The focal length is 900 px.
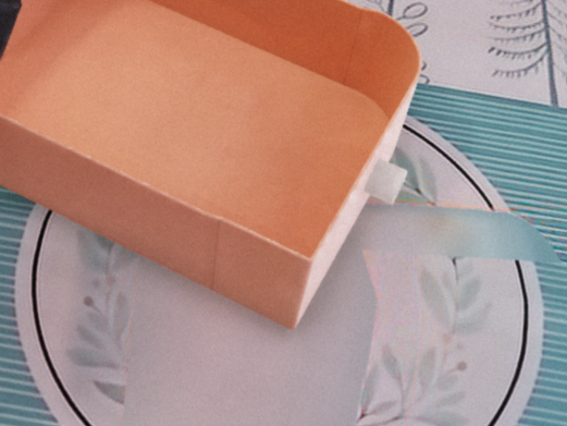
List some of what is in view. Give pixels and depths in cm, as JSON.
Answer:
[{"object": "peach drawer box", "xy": [184, 159], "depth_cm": 39.9}]

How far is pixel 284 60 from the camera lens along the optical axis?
1.450 ft

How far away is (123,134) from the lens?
404 mm

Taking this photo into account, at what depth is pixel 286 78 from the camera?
435 mm

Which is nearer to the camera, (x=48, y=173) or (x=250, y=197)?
(x=48, y=173)

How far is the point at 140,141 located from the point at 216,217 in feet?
0.310

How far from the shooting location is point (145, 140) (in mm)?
403

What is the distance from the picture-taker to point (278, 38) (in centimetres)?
43.4

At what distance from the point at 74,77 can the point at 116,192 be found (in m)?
0.101

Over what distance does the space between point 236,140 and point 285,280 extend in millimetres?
99

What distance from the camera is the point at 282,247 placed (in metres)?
0.318

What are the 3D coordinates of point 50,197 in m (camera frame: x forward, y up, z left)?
(0.369, 0.006, 0.096)

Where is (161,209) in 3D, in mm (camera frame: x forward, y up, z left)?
(336, 1, 46)

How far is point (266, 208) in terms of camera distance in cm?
38.9

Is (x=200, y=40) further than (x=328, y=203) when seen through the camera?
Yes

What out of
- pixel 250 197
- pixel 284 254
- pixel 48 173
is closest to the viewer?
pixel 284 254

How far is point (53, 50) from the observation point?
1.405ft

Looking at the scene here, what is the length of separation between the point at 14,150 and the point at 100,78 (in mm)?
80
